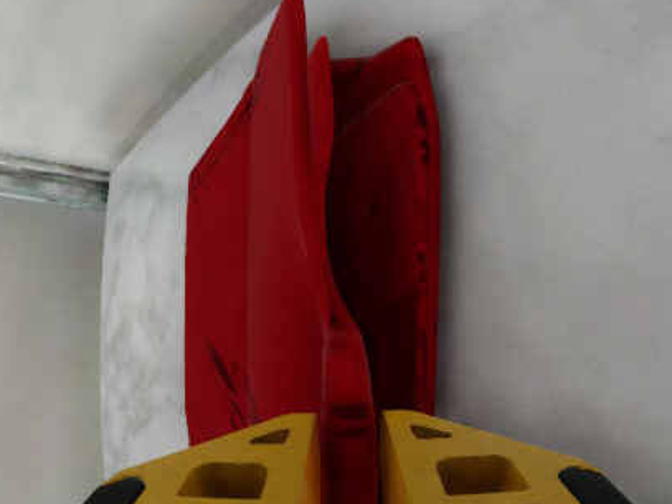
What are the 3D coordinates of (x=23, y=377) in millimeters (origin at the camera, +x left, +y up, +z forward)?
(250, -96, 357)

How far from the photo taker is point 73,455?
368 mm

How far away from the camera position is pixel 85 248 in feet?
1.356

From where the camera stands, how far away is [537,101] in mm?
105

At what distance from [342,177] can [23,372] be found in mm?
349

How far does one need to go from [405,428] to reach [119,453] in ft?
0.920

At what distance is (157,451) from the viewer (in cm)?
24.2

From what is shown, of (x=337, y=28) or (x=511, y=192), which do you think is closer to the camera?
(x=511, y=192)

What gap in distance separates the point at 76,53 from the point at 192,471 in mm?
257

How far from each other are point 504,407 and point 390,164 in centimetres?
6.5

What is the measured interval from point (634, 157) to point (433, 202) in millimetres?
47

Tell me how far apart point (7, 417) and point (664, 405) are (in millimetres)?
425

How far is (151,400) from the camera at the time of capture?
25.3 centimetres

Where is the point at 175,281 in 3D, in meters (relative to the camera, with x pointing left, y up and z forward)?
(0.076, -0.014, 0.240)

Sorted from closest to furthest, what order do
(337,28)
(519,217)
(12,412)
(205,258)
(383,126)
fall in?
(519,217)
(383,126)
(337,28)
(205,258)
(12,412)

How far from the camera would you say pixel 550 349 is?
96mm

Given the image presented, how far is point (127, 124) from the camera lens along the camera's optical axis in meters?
0.330

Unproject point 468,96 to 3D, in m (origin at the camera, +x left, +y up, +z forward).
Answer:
(-0.032, 0.038, 0.121)

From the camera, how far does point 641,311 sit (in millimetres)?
83

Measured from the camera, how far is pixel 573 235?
9.6cm

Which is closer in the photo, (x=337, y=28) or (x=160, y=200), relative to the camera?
(x=337, y=28)

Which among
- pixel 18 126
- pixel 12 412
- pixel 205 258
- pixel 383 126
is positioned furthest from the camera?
pixel 12 412

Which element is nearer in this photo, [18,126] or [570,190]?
[570,190]
